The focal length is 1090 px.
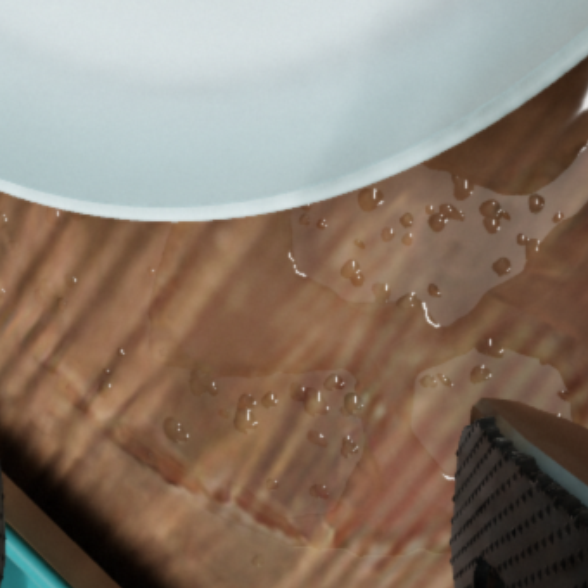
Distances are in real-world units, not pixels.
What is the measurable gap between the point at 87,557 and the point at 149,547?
0.046 ft

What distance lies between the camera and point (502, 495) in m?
0.066

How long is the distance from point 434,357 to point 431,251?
0.66 inches

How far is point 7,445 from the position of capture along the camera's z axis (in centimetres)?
21.5

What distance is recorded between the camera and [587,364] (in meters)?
0.155

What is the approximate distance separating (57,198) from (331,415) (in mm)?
60

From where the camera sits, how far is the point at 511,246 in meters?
0.155

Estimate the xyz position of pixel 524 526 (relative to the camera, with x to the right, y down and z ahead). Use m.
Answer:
(0.013, 0.013, 0.061)

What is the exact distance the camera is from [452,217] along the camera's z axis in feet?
0.513

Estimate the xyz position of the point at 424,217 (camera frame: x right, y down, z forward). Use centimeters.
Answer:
(1.9, -1.1, 15.9)

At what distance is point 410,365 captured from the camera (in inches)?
6.62

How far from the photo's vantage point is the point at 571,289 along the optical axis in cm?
15.2

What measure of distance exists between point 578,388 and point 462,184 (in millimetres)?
34

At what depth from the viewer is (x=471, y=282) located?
0.159 meters

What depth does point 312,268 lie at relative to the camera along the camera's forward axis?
0.558ft

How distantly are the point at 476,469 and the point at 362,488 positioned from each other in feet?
0.352

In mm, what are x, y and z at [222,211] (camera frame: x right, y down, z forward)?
(-9, -10, 132)

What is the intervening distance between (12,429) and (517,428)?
16.0 centimetres
